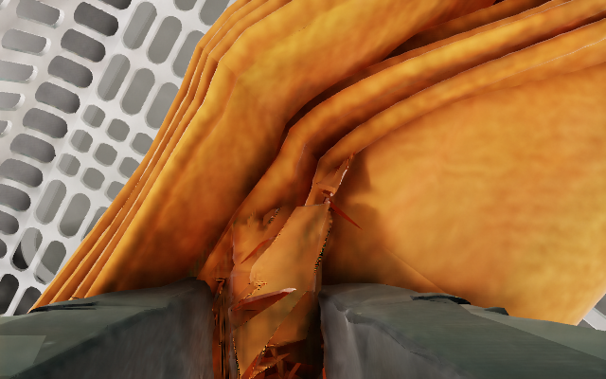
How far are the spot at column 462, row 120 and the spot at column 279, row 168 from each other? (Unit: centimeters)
2.4 centimeters

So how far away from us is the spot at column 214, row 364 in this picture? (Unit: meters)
0.083 meters

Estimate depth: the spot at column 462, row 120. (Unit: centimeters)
8.3 centimeters

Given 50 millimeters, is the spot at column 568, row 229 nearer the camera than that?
no

